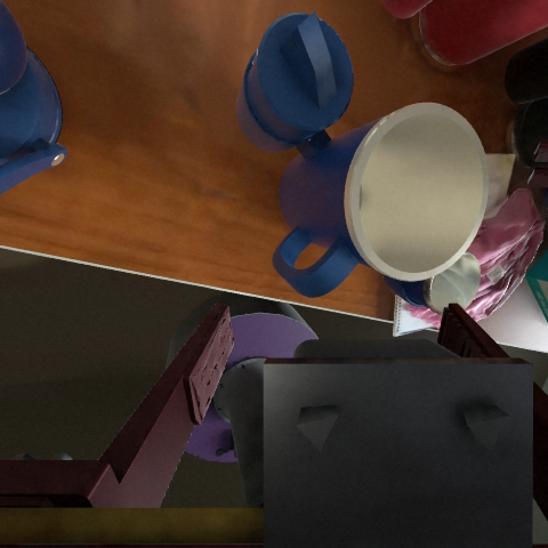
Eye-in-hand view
I want to know the distance between the gripper fingertips and the small blue container at pixel 314,62. Report lengths in centimeters. No need to be exact. Leave out the unit.
Answer:
16
Is the gripper currently to the right of the spot at 445,193, so that it must move left?
Answer:
no
Going 10 centimeters along the direction the fingers point: short of the spot at 445,193 still?
Answer:
yes
How much should the hand move in the plane normal to the approach direction to point right at the spot at 376,184 in centimeters? No need to be exact. Leave out the unit. Count right and up as positive.
Answer:
6, 3
What is the lateral distance, with direction, from the gripper tips to the spot at 401,251 in centimeters? No need to be exact. Leave out the unit. Positive means right.
Answer:
7
How far forward is the spot at 401,251, measured from the fingertips along where the gripper points in centimeters? No need to be exact. Leave out the unit.
Answer:
16
How far ahead along the tool axis is the spot at 376,184 from the TCP in centimeters? No need to be exact. Leave out the unit.
Answer:
27
